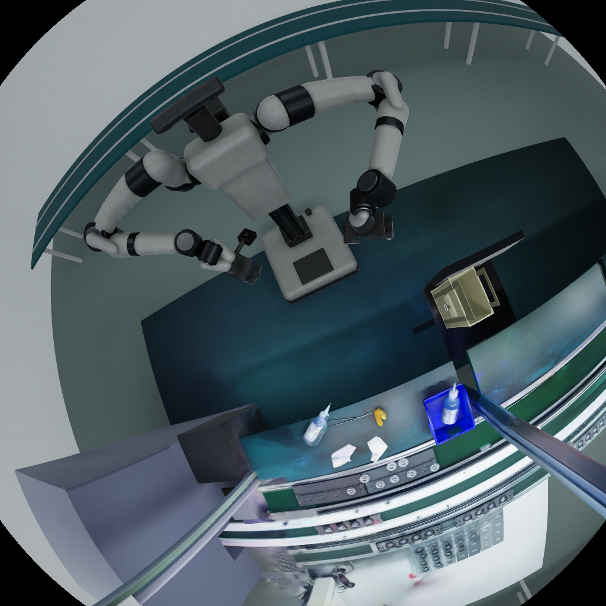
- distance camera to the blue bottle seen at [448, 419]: 67.0 cm
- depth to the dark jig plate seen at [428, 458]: 70.6 cm
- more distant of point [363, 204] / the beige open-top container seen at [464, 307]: the beige open-top container seen at [464, 307]
